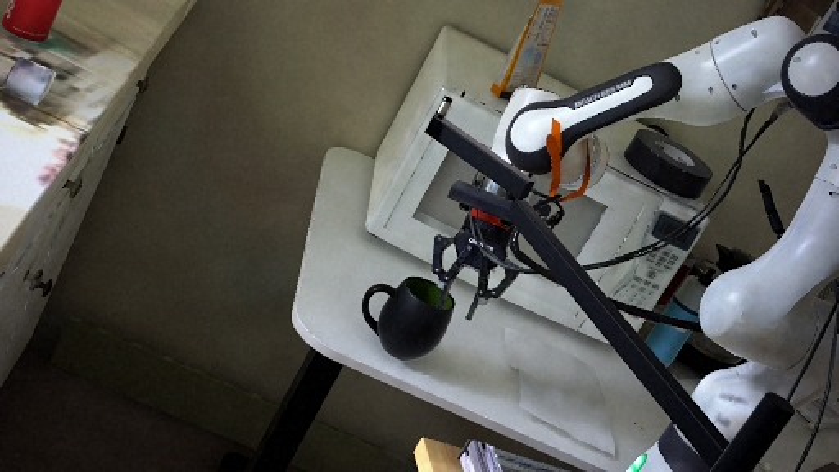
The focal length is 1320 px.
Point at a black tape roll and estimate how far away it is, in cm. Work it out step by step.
Location: (648, 148)
Edge pixels: (630, 142), (706, 187)
Span in the image = √((706 − 630)² + (187 − 142)²) = 88 px
Actual span ≈ 15.5 cm
Depth = focal length × actual span / span in the image = 1320 × 15.5 / 88 = 232.5 cm
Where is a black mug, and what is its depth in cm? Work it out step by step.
Location: (415, 297)
Edge pixels: (395, 288), (435, 349)
Span in the image = √((435 − 395)² + (349 − 288)²) = 73 px
Actual span ≈ 11.0 cm
Depth = focal length × actual span / span in the image = 1320 × 11.0 / 73 = 198.9 cm
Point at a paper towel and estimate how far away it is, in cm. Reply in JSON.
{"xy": [564, 402], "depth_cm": 215.3}
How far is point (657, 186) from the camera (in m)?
2.32
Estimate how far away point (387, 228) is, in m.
2.32
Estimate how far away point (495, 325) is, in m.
2.29
